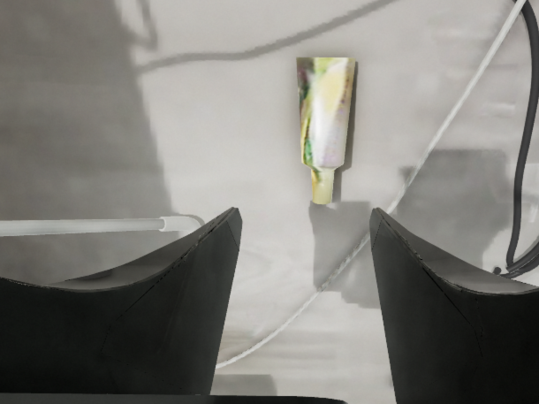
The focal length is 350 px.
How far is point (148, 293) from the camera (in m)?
0.07
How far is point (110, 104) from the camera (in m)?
0.21
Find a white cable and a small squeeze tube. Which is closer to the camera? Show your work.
White cable: at (511, 19), depth ≈ 17.3 cm
Small squeeze tube: at (325, 139), depth ≈ 19.3 cm
Depths: 17.3 < 19.3
Answer: white cable
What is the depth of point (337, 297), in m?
0.28
